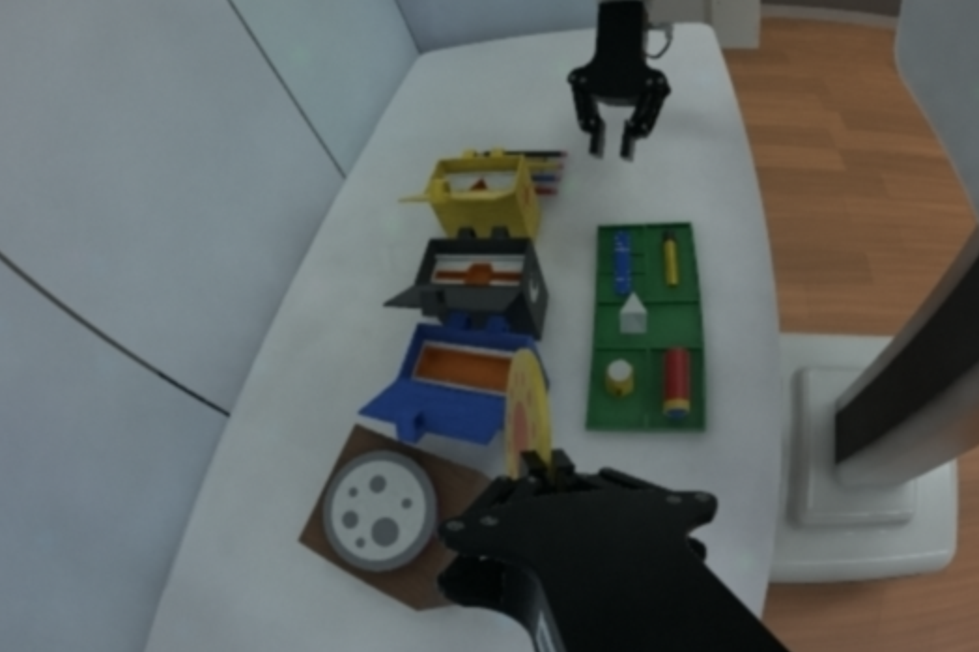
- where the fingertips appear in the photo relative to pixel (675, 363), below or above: below
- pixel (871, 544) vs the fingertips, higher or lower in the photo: lower
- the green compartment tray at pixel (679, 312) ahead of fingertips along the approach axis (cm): 21.8
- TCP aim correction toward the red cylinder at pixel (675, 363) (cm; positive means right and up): 16.5, 0.5
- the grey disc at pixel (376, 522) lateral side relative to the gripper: left
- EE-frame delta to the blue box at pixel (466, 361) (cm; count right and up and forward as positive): -1.6, 0.9, 20.0
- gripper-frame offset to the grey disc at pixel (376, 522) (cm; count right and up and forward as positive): -8.6, -9.4, 11.1
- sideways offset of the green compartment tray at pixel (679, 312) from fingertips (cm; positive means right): 19.5
